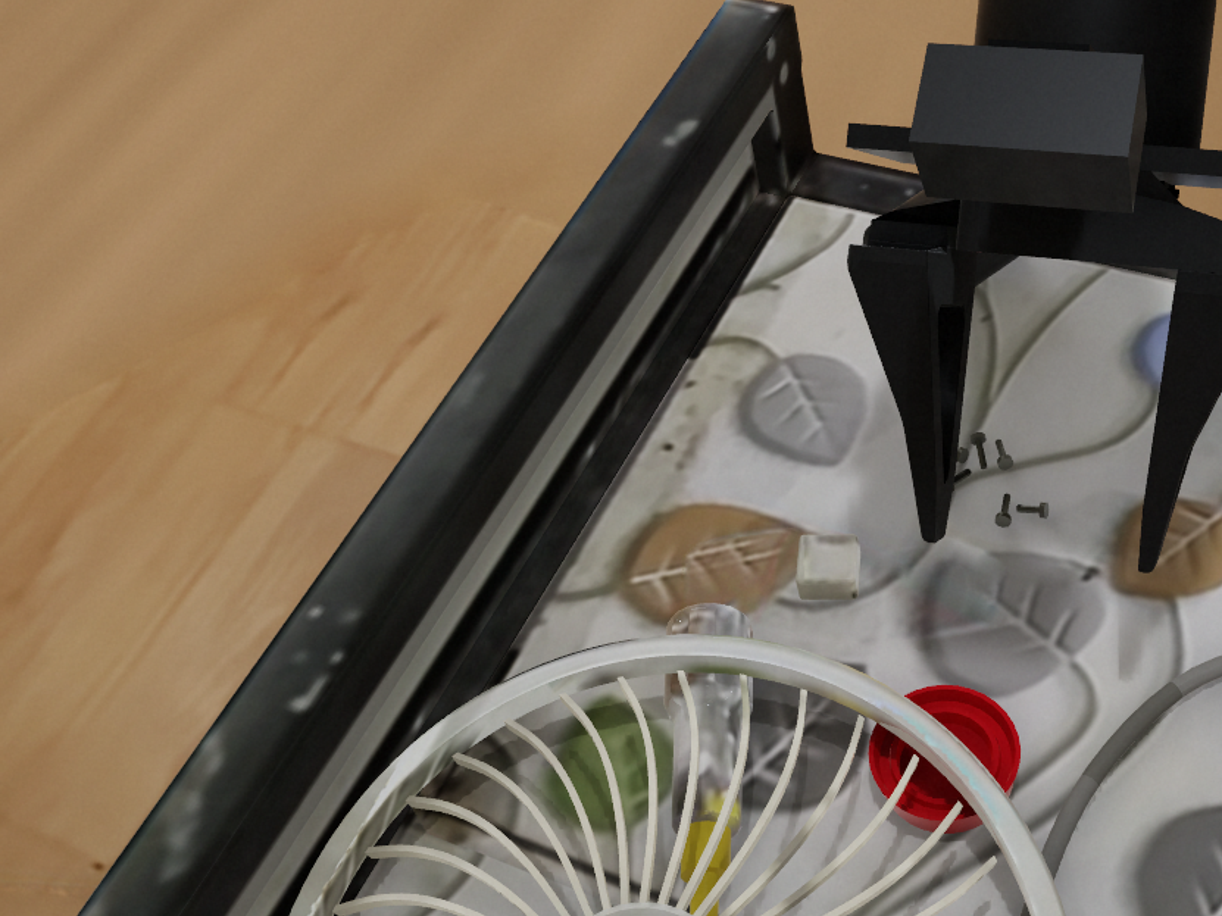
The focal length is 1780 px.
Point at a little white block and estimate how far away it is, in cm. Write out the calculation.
Location: (840, 555)
Endpoints: (827, 534), (827, 599)
Span in the image = 599 - 534 = 65 px
True span ≈ 1.9 cm
Distance = focal length × true span / span in the image = 1780 × 1.9 / 65 = 52.0 cm
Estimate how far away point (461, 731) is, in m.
0.457
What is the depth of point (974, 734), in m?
0.466
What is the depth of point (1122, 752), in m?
0.458
